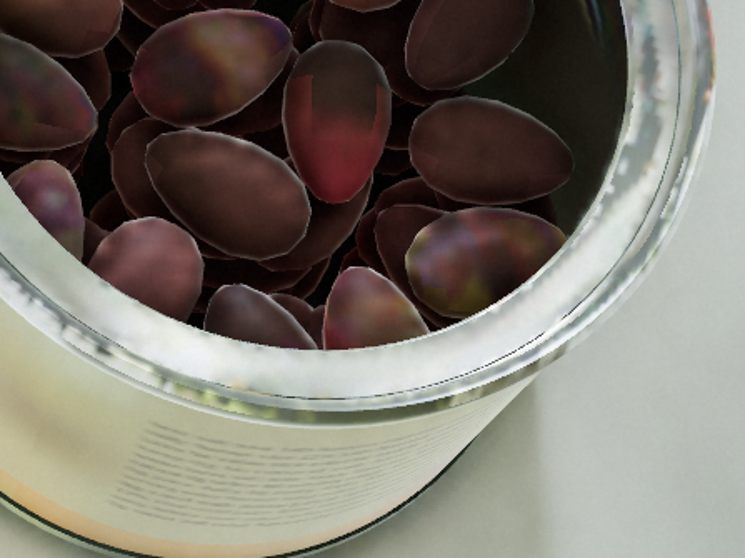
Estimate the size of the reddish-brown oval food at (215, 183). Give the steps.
Physical size: about 1.9 cm
Endpoints: (147, 144), (304, 236)
Apparent size = sqrt((304 - 147)^2 + (236 - 144)^2) = 182 px
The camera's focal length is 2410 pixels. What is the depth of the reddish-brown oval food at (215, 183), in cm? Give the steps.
Depth = focal length * physical size / apparent size = 2410 * 1.9 / 182 = 25.2 cm
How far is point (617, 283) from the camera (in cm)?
23.4
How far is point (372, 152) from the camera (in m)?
0.264
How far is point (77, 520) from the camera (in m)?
0.269
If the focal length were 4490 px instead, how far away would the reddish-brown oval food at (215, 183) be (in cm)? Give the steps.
Depth = focal length * physical size / apparent size = 4490 * 1.9 / 182 = 46.9 cm
